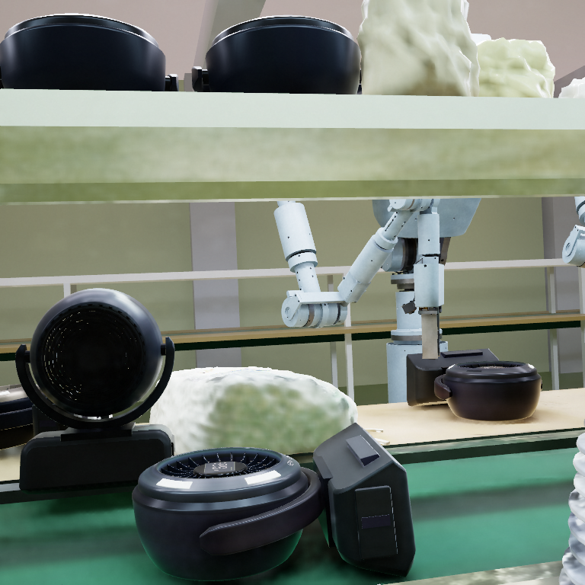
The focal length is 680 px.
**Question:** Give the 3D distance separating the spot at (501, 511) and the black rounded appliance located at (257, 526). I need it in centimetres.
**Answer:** About 35.4 cm

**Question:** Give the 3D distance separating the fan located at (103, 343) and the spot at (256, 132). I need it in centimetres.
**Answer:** About 38.2 cm

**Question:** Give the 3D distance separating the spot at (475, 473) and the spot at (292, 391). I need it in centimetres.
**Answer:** About 29.7 cm

